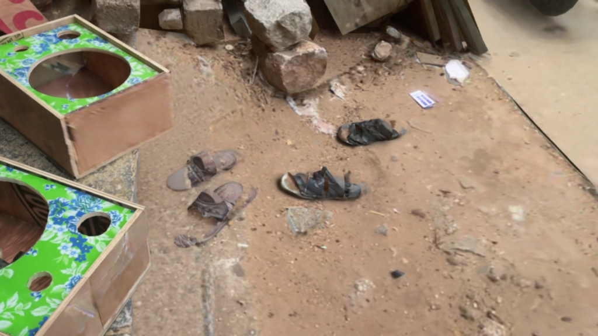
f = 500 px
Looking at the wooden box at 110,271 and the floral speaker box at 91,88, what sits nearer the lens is the wooden box.
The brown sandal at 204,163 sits 1.61 meters from the camera.
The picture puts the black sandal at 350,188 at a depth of 1.78 meters.
